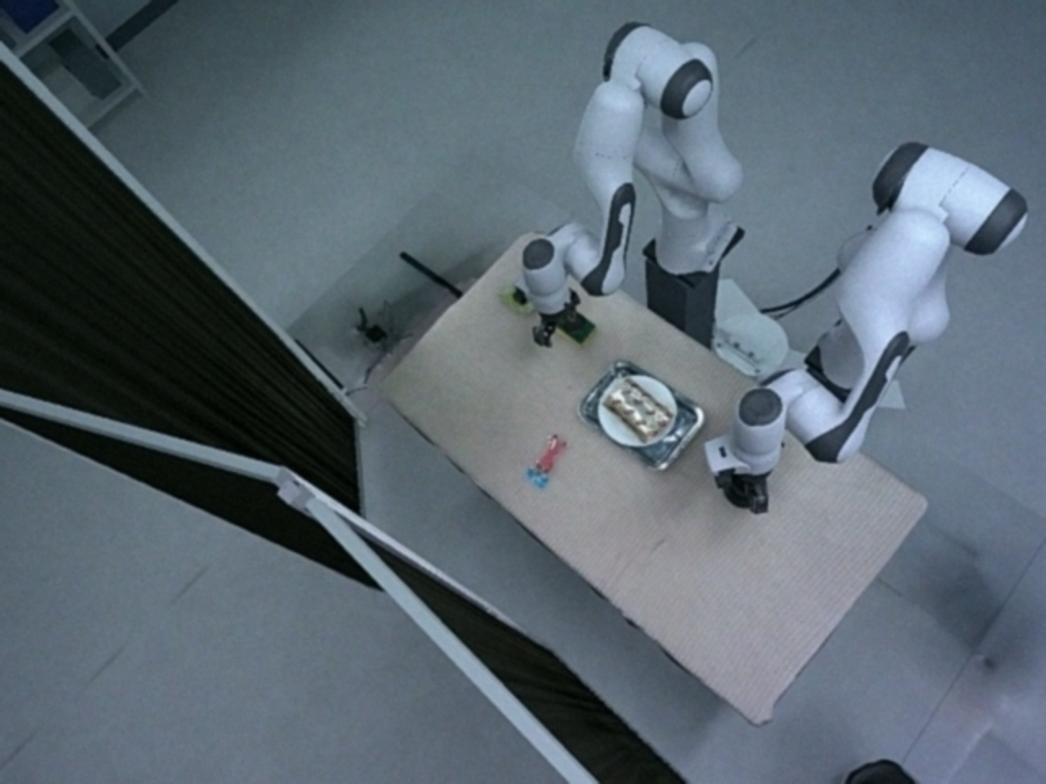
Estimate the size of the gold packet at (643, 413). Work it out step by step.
Real size ≈ 15.2 cm
Edges: (616, 387), (661, 430)
Size in pixels = √((661 - 616)² + (430 - 387)²) = 62 px
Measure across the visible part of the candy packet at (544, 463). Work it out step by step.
Real size ≈ 12.4 cm
Edges: (533, 481), (561, 438)
Size in pixels = √((561 - 533)² + (481 - 438)²) = 51 px
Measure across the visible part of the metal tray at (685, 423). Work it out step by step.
Real size ≈ 26.3 cm
Edges: (597, 382), (686, 444)
Size in pixels = √((686 - 597)² + (444 - 382)²) = 108 px
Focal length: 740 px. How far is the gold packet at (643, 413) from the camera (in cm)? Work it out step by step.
Depth = focal length · real size / size in pixels = 740 · 15.2 / 62 = 181.4 cm
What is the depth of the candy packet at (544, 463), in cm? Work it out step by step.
Depth = focal length · real size / size in pixels = 740 · 12.4 / 51 = 179.9 cm
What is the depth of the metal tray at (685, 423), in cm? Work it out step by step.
Depth = focal length · real size / size in pixels = 740 · 26.3 / 108 = 180.2 cm
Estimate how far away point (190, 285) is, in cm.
171.8
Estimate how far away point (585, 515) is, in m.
1.72
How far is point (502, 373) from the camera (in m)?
1.91
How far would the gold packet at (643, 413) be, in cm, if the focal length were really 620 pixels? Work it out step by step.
Depth = focal length · real size / size in pixels = 620 · 15.2 / 62 = 152.0 cm
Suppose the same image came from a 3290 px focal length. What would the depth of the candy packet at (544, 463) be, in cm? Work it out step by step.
Depth = focal length · real size / size in pixels = 3290 · 12.4 / 51 = 799.9 cm
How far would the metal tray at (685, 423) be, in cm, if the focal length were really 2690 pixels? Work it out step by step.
Depth = focal length · real size / size in pixels = 2690 · 26.3 / 108 = 655.1 cm
